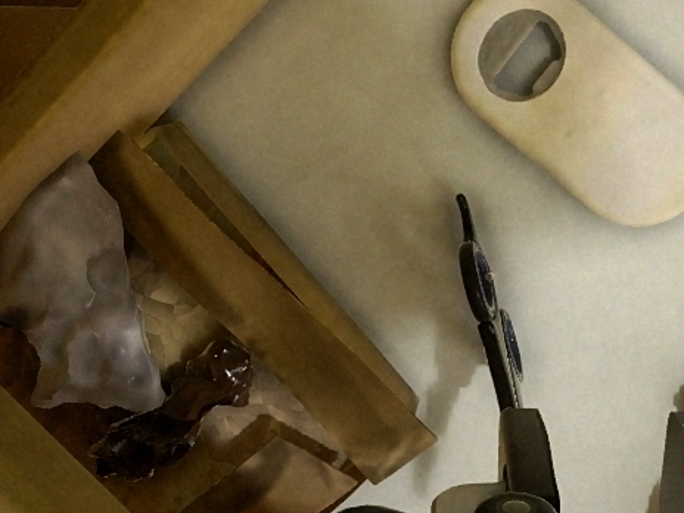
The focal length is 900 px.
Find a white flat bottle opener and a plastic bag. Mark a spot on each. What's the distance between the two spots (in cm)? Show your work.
White flat bottle opener: at (636, 162), depth ≈ 31.5 cm
Plastic bag: at (12, 285), depth ≈ 31.1 cm
Gap across the image ≈ 22.1 cm
Depth gap = 31.5 - 31.1 = 0.4 cm
Straight-line distance = √(gap across the image² + depth gap²) = √(22.1² + 0.4²) = 22.1 cm
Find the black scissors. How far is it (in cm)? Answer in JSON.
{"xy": [490, 322], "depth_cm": 31.0}
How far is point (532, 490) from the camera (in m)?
0.135
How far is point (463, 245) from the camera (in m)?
0.312
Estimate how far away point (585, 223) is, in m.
0.333
